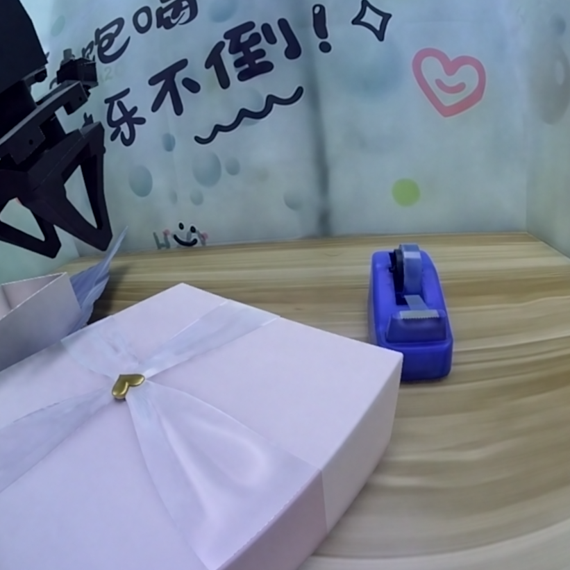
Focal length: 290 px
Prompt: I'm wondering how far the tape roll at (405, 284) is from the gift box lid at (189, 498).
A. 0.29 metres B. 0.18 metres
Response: B

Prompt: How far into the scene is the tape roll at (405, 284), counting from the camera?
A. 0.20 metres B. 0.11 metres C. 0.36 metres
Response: A

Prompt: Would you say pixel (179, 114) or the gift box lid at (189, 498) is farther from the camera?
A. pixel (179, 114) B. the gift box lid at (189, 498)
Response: A

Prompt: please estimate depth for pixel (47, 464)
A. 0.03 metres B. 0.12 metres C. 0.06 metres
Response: C

